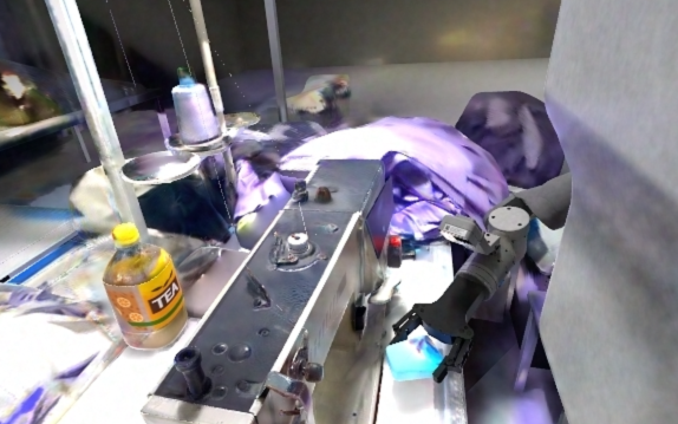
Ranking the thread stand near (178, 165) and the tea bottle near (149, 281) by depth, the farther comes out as the thread stand.
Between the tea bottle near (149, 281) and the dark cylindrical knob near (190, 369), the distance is 13.2 inches.
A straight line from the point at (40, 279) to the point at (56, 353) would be 11.7 inches long.
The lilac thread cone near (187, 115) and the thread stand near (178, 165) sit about 4.1 inches from each other.
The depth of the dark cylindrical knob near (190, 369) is 9.6 inches.
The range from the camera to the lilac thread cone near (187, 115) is 26.1 inches.
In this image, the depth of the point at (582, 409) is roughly 8.2 inches.
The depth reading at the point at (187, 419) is 9.5 inches.
